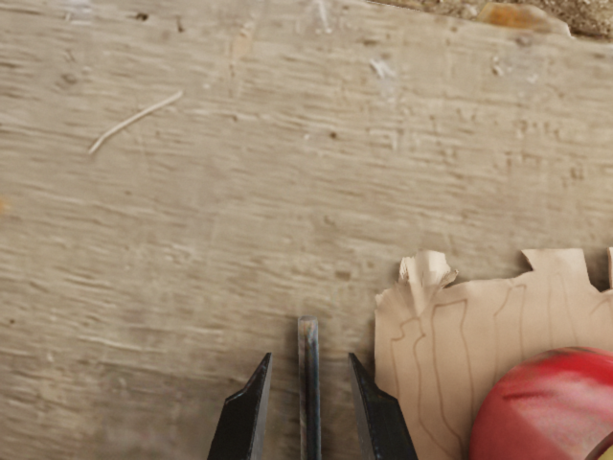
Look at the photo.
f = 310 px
Operator: From the camera, how far is the dark grey rod located at (310, 378) in centimeters? No need to be exact.
Robot: 14 cm
Operator: Is point (562, 347) less than 30 cm out from the lens? Return a boolean.
Robot: true
Operator: How much distance separates the camera from point (268, 136) in centimeters? No need to be exact.
Robot: 15 cm
Operator: Give the depth of point (317, 399) relative to the camera. Report lengths in centimeters. No need to be exact.
Robot: 14 cm
